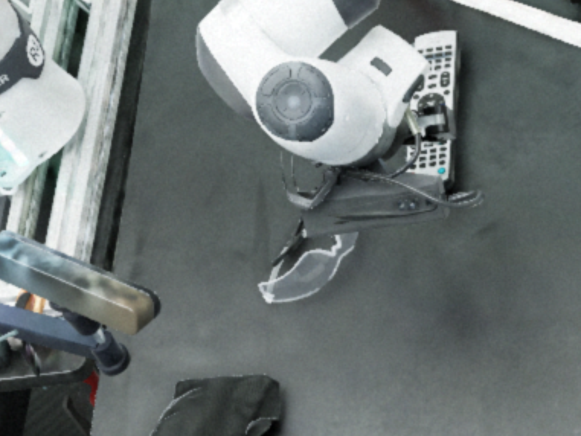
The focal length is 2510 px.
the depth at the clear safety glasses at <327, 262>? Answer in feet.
8.2 feet
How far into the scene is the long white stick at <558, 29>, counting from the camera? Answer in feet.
8.5 feet
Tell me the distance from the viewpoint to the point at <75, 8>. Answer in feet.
9.6 feet
